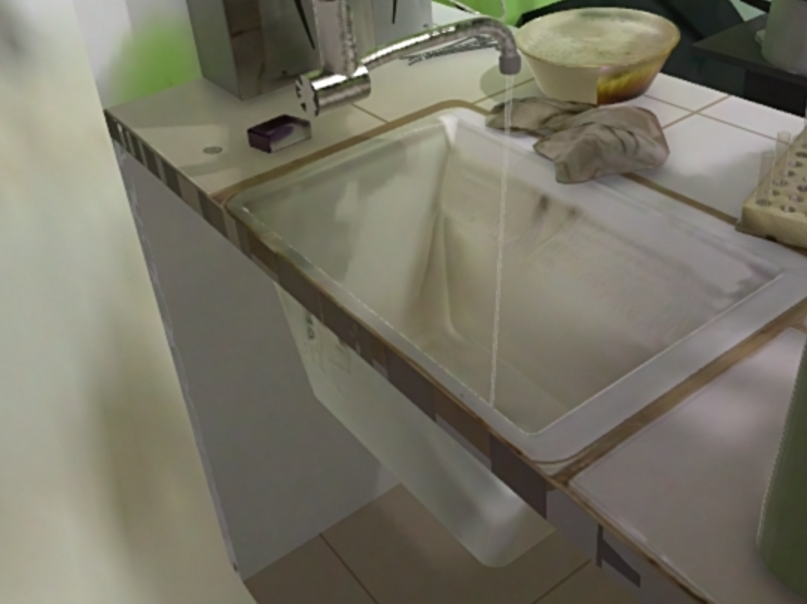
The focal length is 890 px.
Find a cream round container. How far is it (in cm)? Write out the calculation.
Position in the image: (551, 49)
Opposite edges: (522, 56), (668, 56)
Apparent size = 668 - 522 = 146 px
True size ≈ 16.6 cm
Depth = focal length * true size / apparent size = 890 * 16.6 / 146 = 101.2 cm
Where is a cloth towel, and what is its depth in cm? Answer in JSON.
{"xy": [621, 133], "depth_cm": 93.5}
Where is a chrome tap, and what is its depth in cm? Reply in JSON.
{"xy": [320, 95], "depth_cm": 66.1}
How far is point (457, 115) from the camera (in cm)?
108.1
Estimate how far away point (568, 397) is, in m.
0.98
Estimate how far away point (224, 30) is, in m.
1.14
